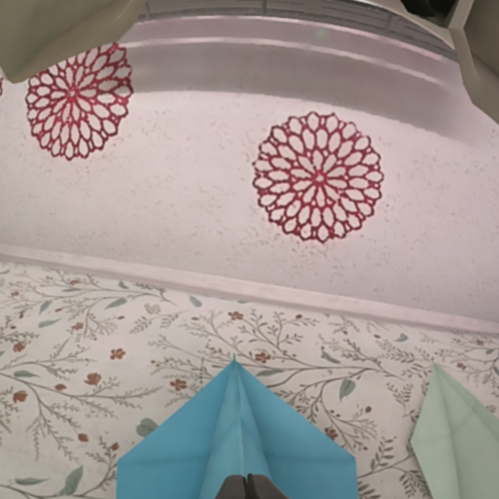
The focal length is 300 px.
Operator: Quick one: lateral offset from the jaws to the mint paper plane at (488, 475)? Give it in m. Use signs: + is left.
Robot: -0.200
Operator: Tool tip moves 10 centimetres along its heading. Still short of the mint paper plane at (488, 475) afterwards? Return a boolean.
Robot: False
